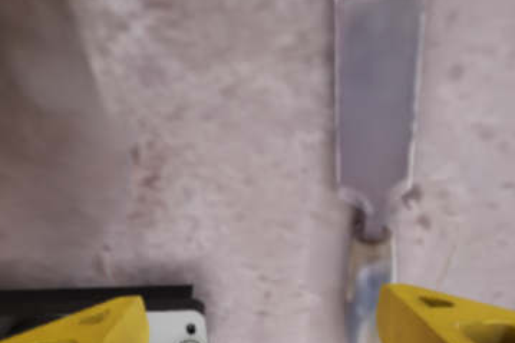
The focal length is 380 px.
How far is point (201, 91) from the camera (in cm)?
19.7
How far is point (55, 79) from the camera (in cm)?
19.2
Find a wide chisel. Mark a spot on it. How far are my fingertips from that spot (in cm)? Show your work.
Where the fingertips would meet: at (261, 308), depth ≈ 9.4 cm
Wide chisel: at (393, 33), depth ≈ 17.5 cm
Forward = object depth − fingertip depth = 17.5 − 9.4 = 8.1 cm
Right of the fingertips ≈ 6.5 cm
Down from the fingertips ≈ -10.1 cm
Total distance = √(forward² + right² + down²) = √(8.1² + 6.5² + (-10.1)²) = 14.5 cm
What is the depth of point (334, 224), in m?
0.242
